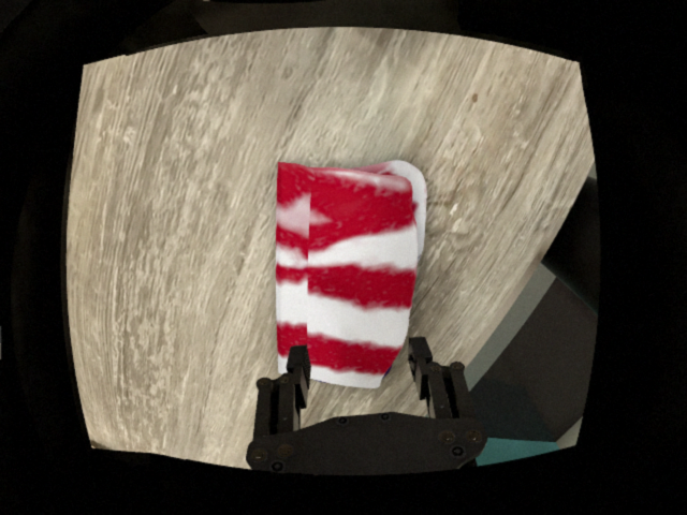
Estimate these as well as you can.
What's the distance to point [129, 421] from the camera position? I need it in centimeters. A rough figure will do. 37 cm
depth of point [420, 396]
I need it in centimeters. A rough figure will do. 15 cm
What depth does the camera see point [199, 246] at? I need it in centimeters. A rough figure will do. 27 cm
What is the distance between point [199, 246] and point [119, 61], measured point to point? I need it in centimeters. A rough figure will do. 17 cm
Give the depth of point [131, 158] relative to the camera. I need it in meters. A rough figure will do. 0.23 m
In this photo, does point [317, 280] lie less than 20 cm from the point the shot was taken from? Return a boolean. false
